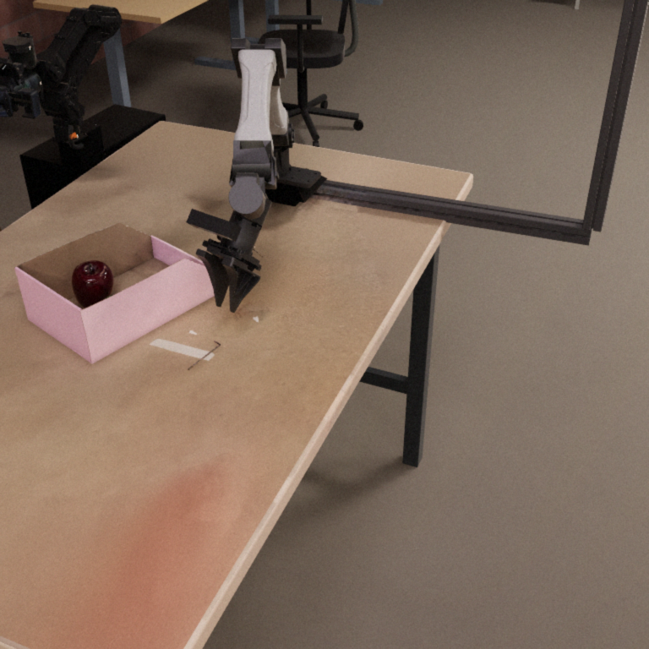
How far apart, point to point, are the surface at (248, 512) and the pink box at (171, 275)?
1.7 feet
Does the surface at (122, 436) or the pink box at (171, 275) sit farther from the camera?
the pink box at (171, 275)
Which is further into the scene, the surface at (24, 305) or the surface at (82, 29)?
the surface at (82, 29)
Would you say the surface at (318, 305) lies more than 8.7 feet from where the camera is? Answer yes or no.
no
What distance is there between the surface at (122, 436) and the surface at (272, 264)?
1.8 feet
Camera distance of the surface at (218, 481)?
4.2 feet
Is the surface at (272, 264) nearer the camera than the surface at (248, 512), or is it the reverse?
the surface at (248, 512)
